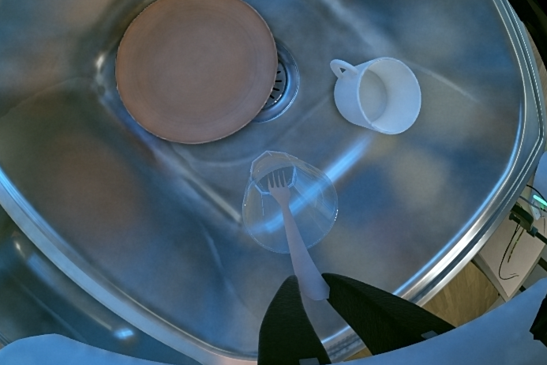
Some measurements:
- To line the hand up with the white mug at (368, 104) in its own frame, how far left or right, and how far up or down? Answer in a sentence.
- Go 0.117 m right and 0.175 m up.
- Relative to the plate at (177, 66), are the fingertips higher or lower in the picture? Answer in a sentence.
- In the picture, the fingertips appear lower than the plate at (177, 66).
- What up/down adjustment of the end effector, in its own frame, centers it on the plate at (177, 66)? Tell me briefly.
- 0.213 m up in the wrist view.
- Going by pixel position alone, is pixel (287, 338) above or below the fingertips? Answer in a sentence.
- Pixel (287, 338) appears below the fingertips in the 2D image.
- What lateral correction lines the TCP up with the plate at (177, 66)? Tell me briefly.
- Something like 0.128 m left.
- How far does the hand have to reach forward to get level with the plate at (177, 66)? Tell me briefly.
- Approximately 0.109 m.
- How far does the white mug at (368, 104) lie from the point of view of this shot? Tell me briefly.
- 0.274 m, roughly.
